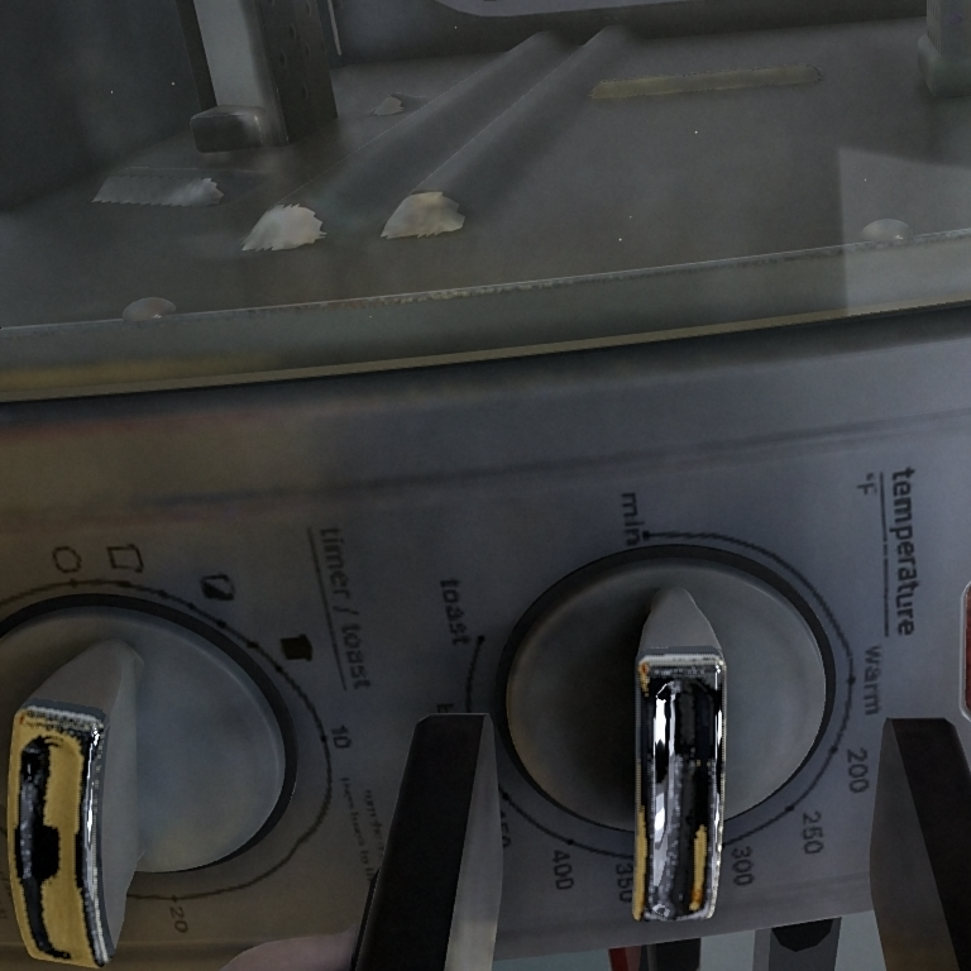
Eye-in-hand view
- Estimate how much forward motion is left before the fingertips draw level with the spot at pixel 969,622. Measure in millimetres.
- The forward offset of the spot at pixel 969,622 from the gripper's fingertips along the approach axis is 21 mm.
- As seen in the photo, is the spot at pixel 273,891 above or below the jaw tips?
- In the photo, the spot at pixel 273,891 is below the jaw tips.
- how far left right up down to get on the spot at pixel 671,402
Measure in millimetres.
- Centering the claw on the spot at pixel 671,402 means moving it 1 mm to the left and 34 mm up.
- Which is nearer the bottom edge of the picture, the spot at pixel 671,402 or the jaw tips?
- The jaw tips are nearer the bottom of the picture than the spot at pixel 671,402.
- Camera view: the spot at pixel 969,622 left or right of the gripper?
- The lateral correction needed for the spot at pixel 969,622 is to the right.
